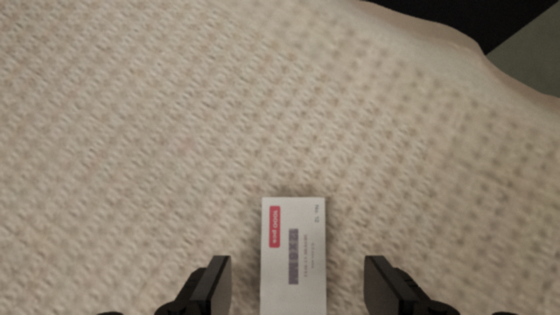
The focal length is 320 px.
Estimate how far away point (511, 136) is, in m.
0.17
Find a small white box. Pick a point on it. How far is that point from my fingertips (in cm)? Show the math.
Where the fingertips would meet: pixel (298, 280), depth ≈ 13.1 cm
Small white box: pixel (306, 274), depth ≈ 14.3 cm
Forward = object depth − fingertip depth = 14.3 − 13.1 = 1.2 cm
Right of the fingertips ≈ 0.5 cm
Down from the fingertips ≈ 0.2 cm
Distance = √(forward² + right² + down²) = √(1.2² + 0.5² + 0.2²) = 1.3 cm
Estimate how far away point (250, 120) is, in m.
0.17
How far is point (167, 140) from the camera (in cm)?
17.1
